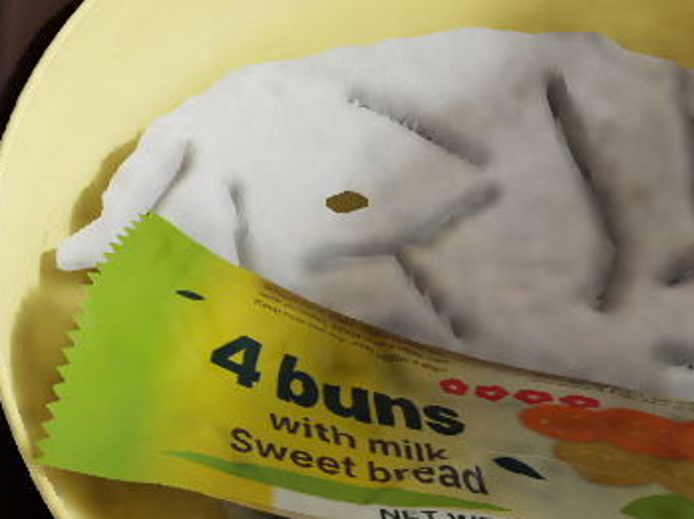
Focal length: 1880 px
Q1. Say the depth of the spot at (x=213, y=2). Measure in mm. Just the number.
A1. 338

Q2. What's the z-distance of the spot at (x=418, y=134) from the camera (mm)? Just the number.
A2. 324

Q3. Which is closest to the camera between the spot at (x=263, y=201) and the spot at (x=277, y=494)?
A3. spot at (x=277, y=494)

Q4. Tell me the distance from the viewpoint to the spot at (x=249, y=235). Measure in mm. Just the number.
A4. 302

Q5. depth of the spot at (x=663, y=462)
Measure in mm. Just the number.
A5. 270

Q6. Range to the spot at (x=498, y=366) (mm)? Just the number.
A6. 284

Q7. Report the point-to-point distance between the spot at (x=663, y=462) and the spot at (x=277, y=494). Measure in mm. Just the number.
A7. 57

